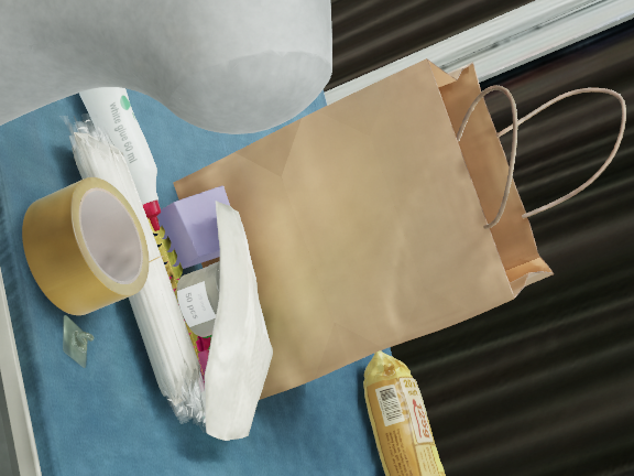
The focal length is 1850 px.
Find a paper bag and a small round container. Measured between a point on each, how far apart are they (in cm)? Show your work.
Paper bag: pixel (397, 224), depth ~ 153.9 cm
Small round container: pixel (192, 283), depth ~ 151.5 cm
Gap across the image ~ 17.8 cm
Depth gap = 153.9 - 151.5 = 2.4 cm
Straight-line distance = sqrt(gap across the image**2 + depth gap**2) = sqrt(17.8**2 + 2.4**2) = 18.0 cm
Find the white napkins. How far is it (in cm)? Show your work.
Position in the image: (226, 414)
Opposite edges: (233, 439), (246, 240)
Size in the image = sqrt((246 - 233)**2 + (439 - 240)**2) = 199 px
Physical size ~ 16.5 cm
Depth = focal length * physical size / size in the image = 1850 * 16.5 / 199 = 153.4 cm
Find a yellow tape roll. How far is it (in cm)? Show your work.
Position in the image: (90, 271)
Opposite edges: (61, 188), (109, 305)
Size in the image = sqrt((109 - 61)**2 + (305 - 188)**2) = 126 px
Physical size ~ 9.7 cm
Depth = focal length * physical size / size in the image = 1850 * 9.7 / 126 = 142.4 cm
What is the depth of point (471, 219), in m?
1.507
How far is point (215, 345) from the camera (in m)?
1.483
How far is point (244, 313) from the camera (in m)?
1.513
